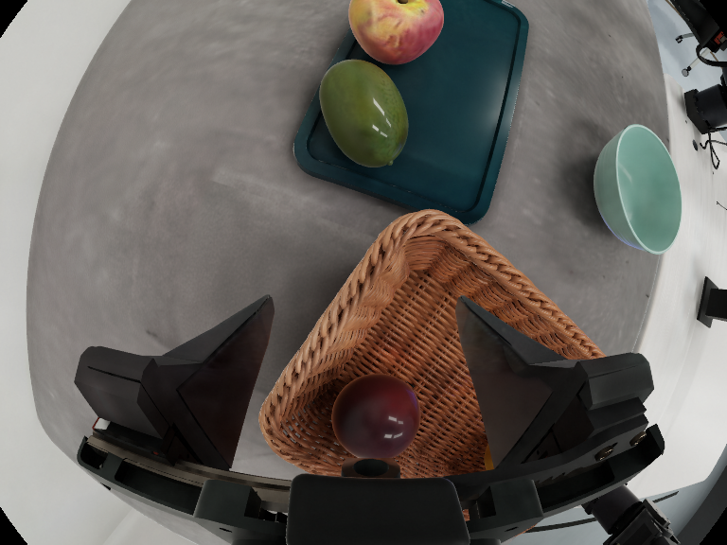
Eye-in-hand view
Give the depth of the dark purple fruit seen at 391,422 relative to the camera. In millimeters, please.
I'd estimate 165 millimeters.
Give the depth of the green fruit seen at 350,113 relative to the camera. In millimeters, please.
I'd estimate 167 millimeters.
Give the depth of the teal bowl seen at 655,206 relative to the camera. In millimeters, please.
I'd estimate 201 millimeters.
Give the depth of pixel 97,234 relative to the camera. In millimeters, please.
I'd estimate 224 millimeters.
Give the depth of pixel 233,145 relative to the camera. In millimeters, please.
I'd estimate 221 millimeters.
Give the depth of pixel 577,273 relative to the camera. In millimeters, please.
I'd estimate 233 millimeters.
